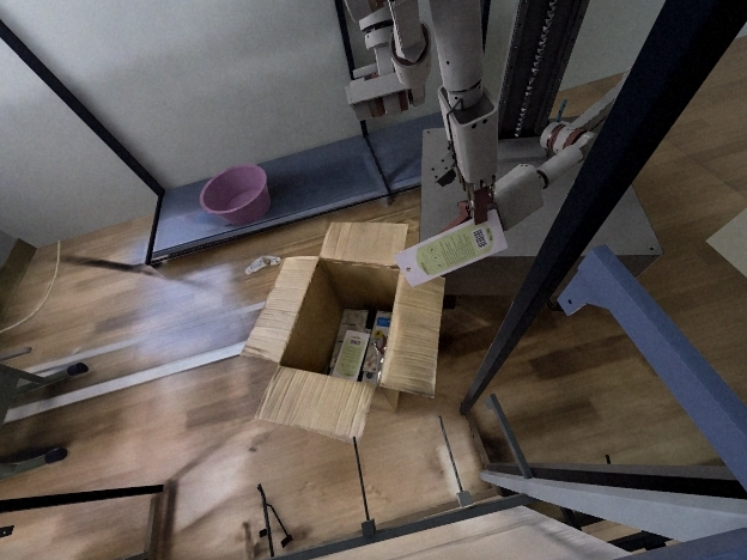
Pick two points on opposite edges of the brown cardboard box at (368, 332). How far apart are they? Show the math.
Physical span ≈ 45.9 cm
Endpoints: (256, 322), (438, 339)
Span in the image = √((438 − 256)² + (339 − 322)²) = 183 px
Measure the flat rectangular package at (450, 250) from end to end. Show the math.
Physical span ≈ 18.3 cm
Endpoints: (403, 272), (501, 227)
Span in the image = √((501 − 403)² + (272 − 227)²) = 108 px
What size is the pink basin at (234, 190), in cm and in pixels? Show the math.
Physical span ≈ 29.9 cm
Endpoints: (200, 201), (268, 190)
Span in the image = √((268 − 200)² + (201 − 190)²) = 69 px
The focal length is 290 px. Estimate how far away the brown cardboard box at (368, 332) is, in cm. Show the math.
Depth = focal length × physical span / span in the image = 290 × 45.9 / 183 = 72.7 cm
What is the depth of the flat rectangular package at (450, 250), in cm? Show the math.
Depth = focal length × physical span / span in the image = 290 × 18.3 / 108 = 49.1 cm
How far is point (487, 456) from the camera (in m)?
0.870
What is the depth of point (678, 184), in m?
1.248
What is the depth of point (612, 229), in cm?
72.5
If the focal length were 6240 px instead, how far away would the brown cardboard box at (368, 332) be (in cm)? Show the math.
Depth = focal length × physical span / span in the image = 6240 × 45.9 / 183 = 1565.1 cm
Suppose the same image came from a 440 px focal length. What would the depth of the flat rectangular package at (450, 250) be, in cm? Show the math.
Depth = focal length × physical span / span in the image = 440 × 18.3 / 108 = 74.6 cm
